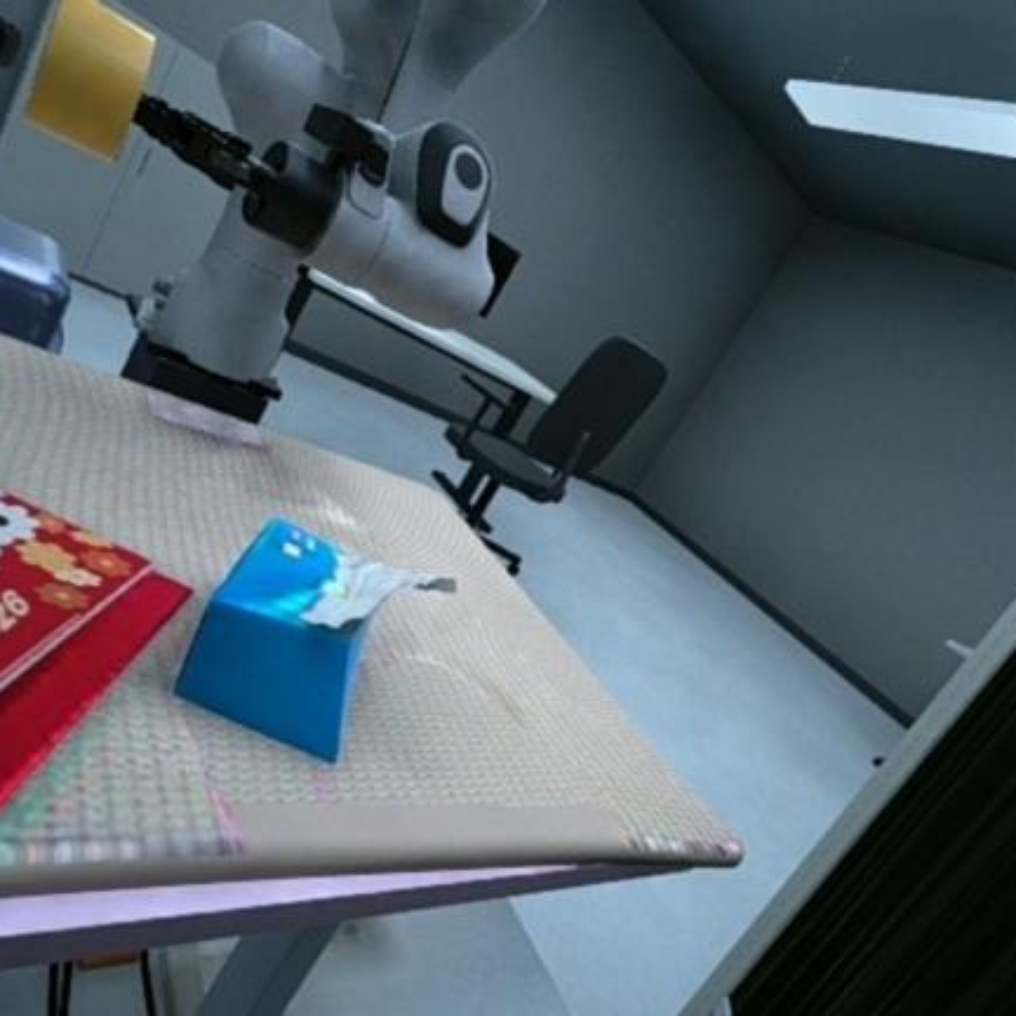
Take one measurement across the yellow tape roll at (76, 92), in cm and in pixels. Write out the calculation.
Actual size ≈ 8.4 cm
Edge pixels: (68, 143), (112, 12)
Size in pixels = √((112 - 68)² + (143 - 12)²) = 138 px
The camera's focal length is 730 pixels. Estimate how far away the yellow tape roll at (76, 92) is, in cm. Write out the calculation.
Depth = focal length · actual size / size in pixels = 730 · 8.4 / 138 = 44.4 cm
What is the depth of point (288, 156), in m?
0.572
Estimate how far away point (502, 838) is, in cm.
43.9
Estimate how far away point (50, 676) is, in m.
0.351
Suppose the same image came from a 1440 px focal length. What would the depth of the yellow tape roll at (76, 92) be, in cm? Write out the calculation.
Depth = focal length · actual size / size in pixels = 1440 · 8.4 / 138 = 87.7 cm
